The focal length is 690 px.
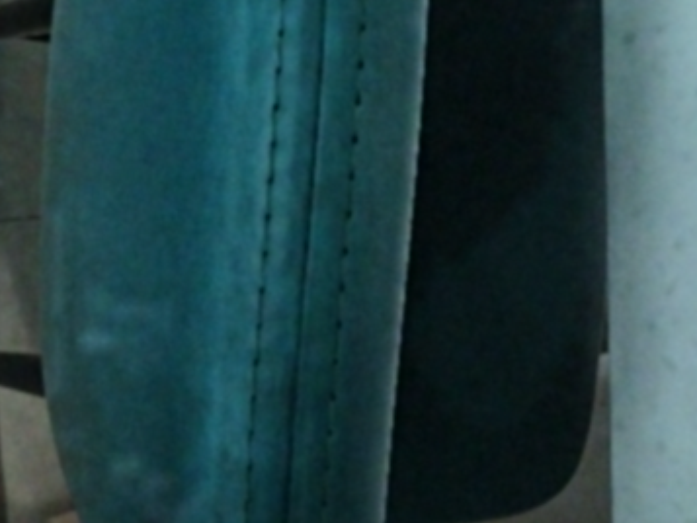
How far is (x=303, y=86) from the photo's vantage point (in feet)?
0.275

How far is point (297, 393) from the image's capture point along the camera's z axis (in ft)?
0.282

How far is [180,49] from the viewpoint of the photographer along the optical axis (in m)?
0.106

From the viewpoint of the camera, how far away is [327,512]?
89 mm

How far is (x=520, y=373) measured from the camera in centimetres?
46.2

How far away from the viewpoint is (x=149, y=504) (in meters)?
0.114
